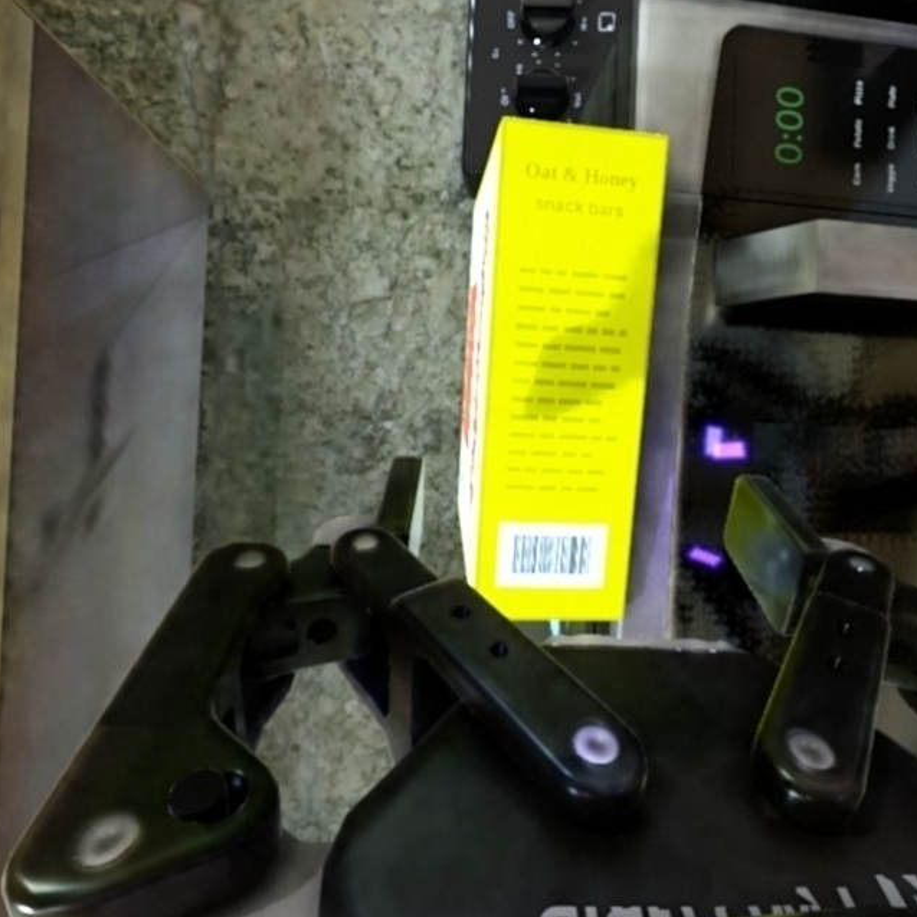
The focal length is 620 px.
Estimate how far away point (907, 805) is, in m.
0.074
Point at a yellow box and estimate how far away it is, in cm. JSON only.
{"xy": [546, 562], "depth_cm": 20.1}
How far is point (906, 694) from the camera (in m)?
0.122
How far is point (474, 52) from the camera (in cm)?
55.1
